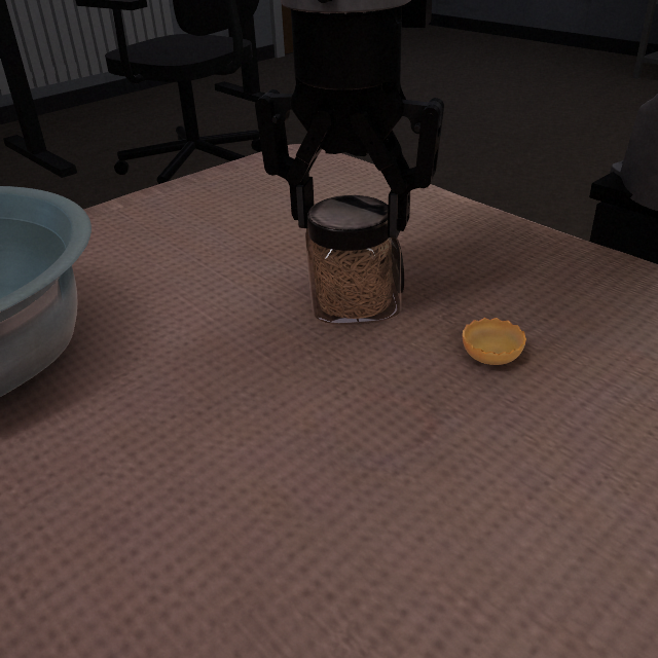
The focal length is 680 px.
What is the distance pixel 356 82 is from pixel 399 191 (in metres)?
0.091

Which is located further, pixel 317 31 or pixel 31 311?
pixel 31 311

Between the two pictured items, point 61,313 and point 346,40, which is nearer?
point 346,40

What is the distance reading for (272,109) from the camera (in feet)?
1.672

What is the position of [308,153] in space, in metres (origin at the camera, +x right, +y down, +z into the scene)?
(-0.015, -0.131, 0.510)

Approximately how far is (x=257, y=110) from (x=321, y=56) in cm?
7.9

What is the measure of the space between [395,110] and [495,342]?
7.66 inches

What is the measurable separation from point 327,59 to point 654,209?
432 millimetres

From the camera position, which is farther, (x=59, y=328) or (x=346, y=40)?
(x=59, y=328)

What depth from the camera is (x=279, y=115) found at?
0.512 m

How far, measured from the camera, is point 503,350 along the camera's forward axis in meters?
0.533

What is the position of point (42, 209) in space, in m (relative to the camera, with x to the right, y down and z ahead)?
(-0.241, -0.101, 0.577)

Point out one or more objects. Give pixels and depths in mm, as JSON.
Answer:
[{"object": "glass jar", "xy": [375, 282], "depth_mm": 544}, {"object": "yellow dome", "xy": [485, 335], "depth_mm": 545}]

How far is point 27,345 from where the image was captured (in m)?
0.486

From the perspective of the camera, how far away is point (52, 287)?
49.7 cm

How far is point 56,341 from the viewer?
51.7cm

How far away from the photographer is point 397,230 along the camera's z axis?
1.761ft

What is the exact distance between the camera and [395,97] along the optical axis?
1.562 feet
